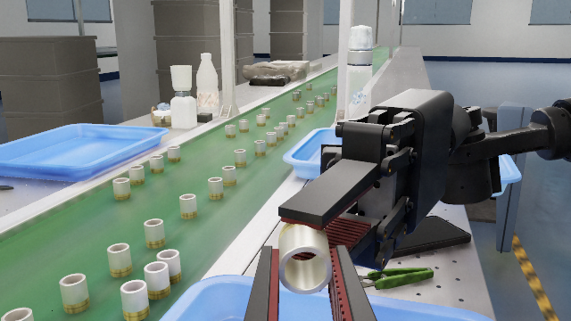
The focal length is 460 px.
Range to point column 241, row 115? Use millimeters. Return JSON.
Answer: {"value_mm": 1438}
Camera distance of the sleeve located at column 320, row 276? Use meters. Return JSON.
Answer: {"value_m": 0.201}
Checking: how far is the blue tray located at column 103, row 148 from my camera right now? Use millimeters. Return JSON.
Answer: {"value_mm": 1012}
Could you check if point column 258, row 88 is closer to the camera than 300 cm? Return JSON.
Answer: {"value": true}
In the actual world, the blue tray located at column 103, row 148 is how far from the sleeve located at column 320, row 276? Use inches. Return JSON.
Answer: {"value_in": 35.9}
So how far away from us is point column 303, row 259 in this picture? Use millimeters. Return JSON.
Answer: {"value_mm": 228}
